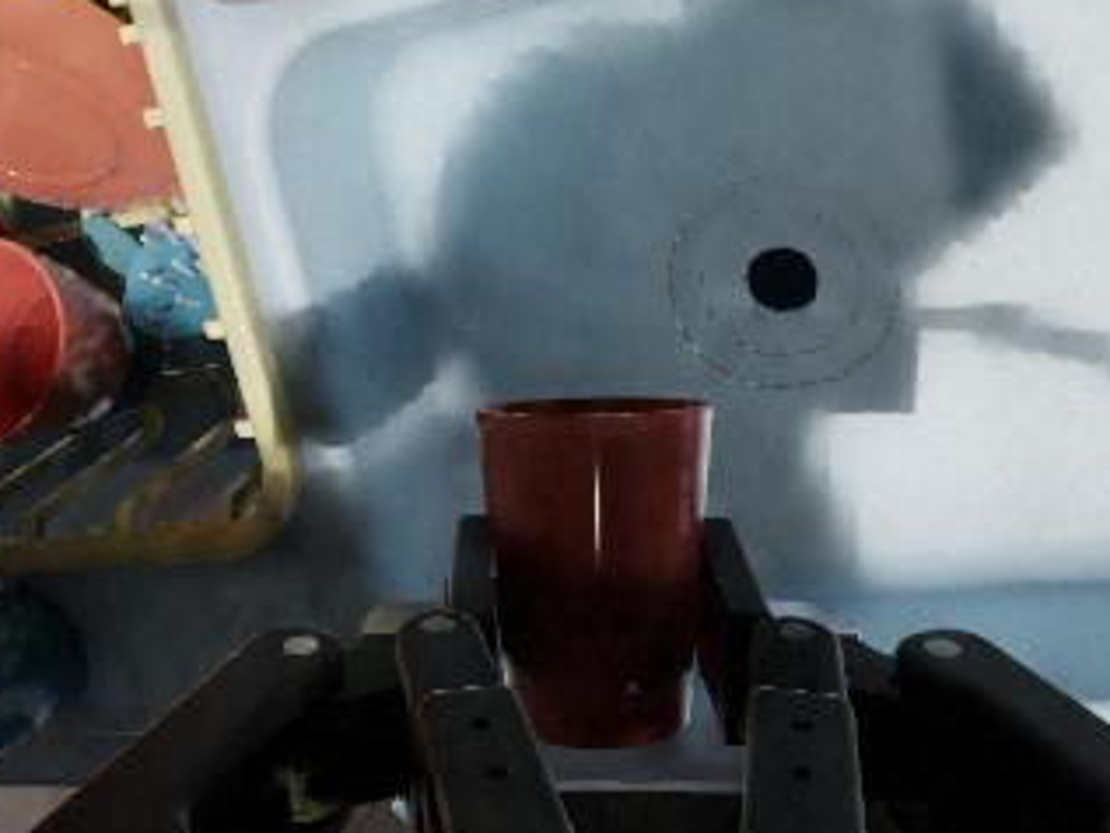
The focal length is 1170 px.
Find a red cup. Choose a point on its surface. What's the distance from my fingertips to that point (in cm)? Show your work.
Where the fingertips would meet: pixel (591, 561), depth: about 20.9 cm
Red cup: pixel (611, 523), depth: about 18.2 cm
Forward = object depth - fingertip depth = 18.2 - 20.9 = -2.7 cm
Right of the fingertips: about 0.1 cm
Down from the fingertips: about -1.2 cm
Distance = sqrt(forward^2 + right^2 + down^2) = sqrt((-2.7)^2 + 0.1^2 + (-1.2)^2) = 3.0 cm
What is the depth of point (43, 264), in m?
0.312
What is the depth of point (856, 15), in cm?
27.0
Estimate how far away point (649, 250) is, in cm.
30.2
